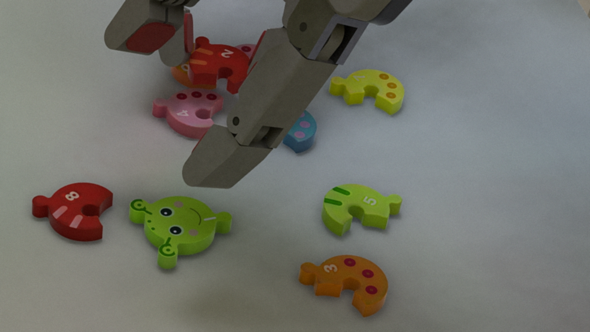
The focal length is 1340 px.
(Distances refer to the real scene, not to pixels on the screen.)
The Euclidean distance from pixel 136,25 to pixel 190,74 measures 15.2 cm.
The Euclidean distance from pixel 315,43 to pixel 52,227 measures 26.5 cm.
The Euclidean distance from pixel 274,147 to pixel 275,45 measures 17.9 cm.
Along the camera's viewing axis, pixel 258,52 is 103.7 cm out.
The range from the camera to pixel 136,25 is 91.6 cm.
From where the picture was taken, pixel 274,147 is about 87.6 cm away.
